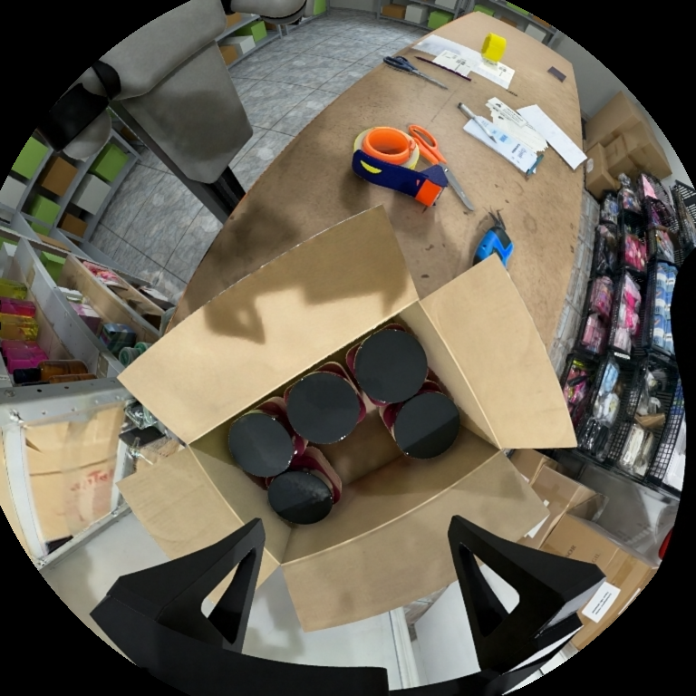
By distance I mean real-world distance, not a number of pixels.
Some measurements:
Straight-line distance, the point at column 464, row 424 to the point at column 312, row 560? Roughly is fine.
That's roughly 26 cm.
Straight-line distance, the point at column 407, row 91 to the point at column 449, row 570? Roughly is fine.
That's roughly 80 cm.
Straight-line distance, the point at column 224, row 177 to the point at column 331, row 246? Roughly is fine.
That's roughly 66 cm.
